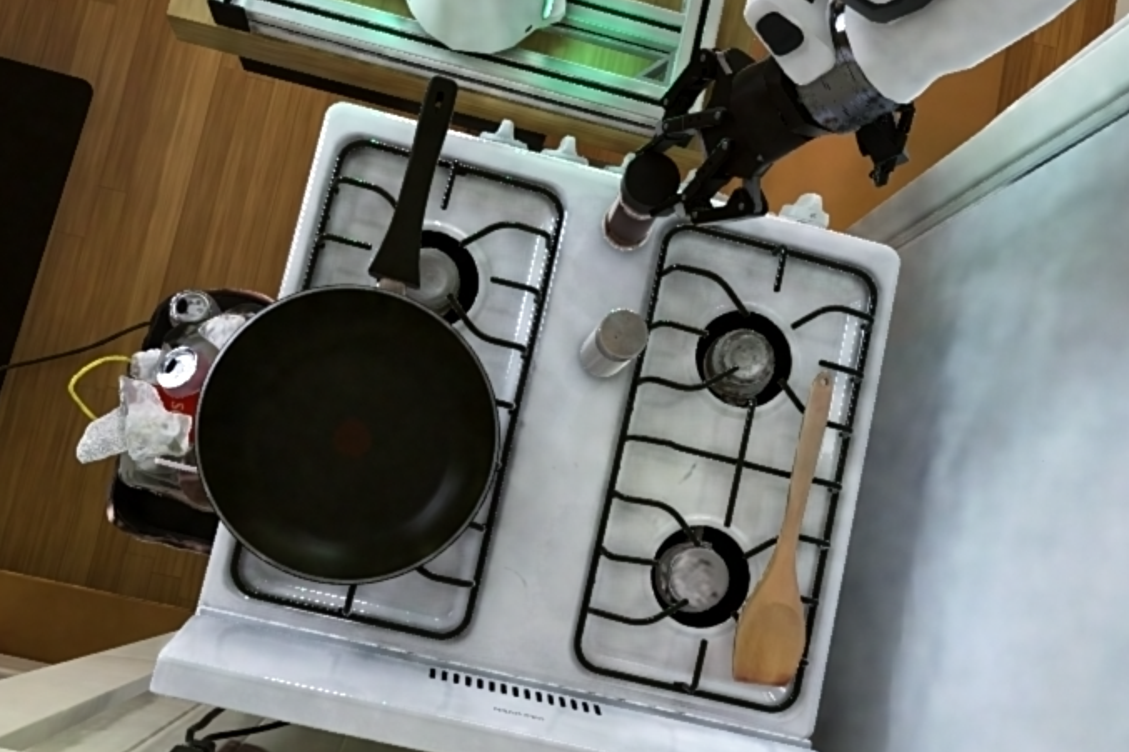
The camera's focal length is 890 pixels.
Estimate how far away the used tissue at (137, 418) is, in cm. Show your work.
True span ≈ 10.9 cm
Opposite edges: (95, 420), (191, 417)
Apparent span = √((191 − 95)² + (420 − 417)²) = 96 px
Depth = focal length × true span / apparent span = 890 × 10.9 / 96 = 101.1 cm
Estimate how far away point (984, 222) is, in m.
0.930
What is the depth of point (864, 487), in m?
1.049
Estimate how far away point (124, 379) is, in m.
1.031
